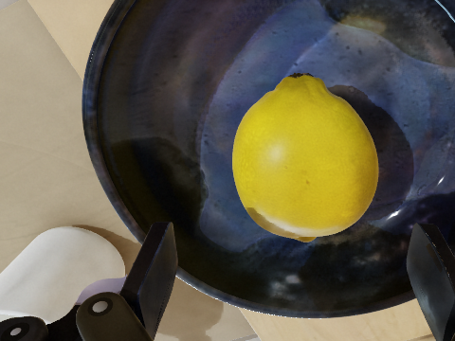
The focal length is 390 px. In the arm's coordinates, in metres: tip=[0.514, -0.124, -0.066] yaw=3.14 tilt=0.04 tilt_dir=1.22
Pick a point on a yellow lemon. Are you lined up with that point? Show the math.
Yellow lemon: pixel (313, 138)
Spot straight below the gripper: (290, 211)
Error right in the picture ≈ 0.009 m
Error up in the picture ≈ 0.029 m
Picture right, in the arm's axes = (cos(yaw), sin(yaw)) = (cos(3.14), sin(3.14)) = (-1.000, 0.002)
Picture up, in the arm's axes = (-sin(yaw), cos(yaw)) = (-0.002, -1.000)
Move = error right * picture right + error up * picture up = 0.009 * (-1.000, 0.002) + 0.029 * (-0.002, -1.000) = (-0.009, -0.029) m
New position = tip + move = (0.514, -0.124) + (-0.009, -0.029) = (0.505, -0.153) m
Distance to move = sqrt((-0.009)^2 + (-0.029)^2) = 0.030 m
Lined up (within 0.02 m)? 0.030 >= 0.02, so no
